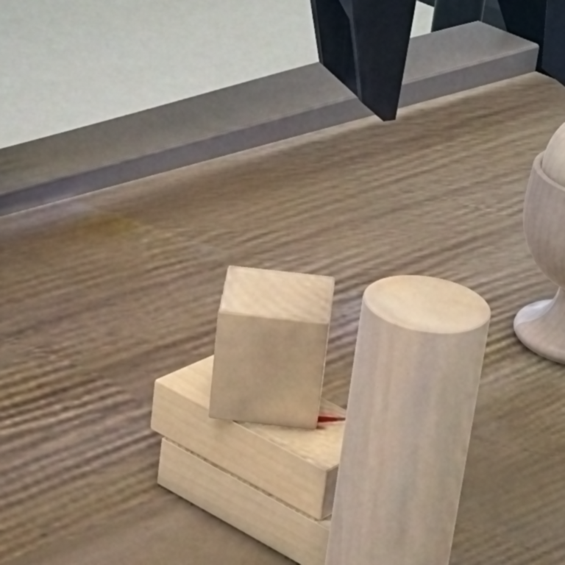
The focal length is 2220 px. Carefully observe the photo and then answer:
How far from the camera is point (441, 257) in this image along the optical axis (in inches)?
29.90

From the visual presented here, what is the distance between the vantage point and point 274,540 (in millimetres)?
576

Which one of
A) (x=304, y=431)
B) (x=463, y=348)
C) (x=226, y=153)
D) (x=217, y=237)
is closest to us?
(x=463, y=348)

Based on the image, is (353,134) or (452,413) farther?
(353,134)

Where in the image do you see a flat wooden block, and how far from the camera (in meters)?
[254,514], 0.579 meters

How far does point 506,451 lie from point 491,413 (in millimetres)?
22

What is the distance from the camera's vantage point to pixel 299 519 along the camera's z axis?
568mm

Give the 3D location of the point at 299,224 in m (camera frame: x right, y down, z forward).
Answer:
(0.006, -0.020, 0.771)

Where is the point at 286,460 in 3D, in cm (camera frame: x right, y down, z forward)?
(0.1, 4.6, 56.7)

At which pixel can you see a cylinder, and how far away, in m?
(409,452), 0.512 m

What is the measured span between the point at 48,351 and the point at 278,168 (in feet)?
0.583

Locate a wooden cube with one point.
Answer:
[248,360]

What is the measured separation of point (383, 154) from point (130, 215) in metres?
0.122

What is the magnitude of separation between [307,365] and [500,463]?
9.2 centimetres

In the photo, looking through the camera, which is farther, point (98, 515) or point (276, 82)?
point (276, 82)

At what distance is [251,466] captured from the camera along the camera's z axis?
0.576 m

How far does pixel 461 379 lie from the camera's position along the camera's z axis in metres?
0.507

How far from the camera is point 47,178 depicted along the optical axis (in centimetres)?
76.1

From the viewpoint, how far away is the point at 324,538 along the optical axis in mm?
564

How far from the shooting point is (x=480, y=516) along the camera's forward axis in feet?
1.987
